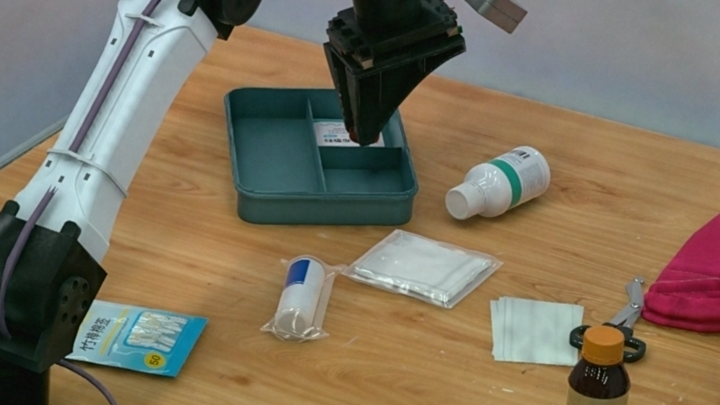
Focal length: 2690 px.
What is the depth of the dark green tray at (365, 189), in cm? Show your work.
True size ≈ 16.3 cm
Opposite edges: (230, 155), (411, 157)
Apparent size = √((411 − 230)² + (157 − 155)²) = 181 px
Depth = focal length × true size ÷ apparent size = 2690 × 16.3 ÷ 181 = 242.2 cm
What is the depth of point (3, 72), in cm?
240.0
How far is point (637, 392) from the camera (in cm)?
202.4
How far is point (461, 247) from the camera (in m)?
2.223
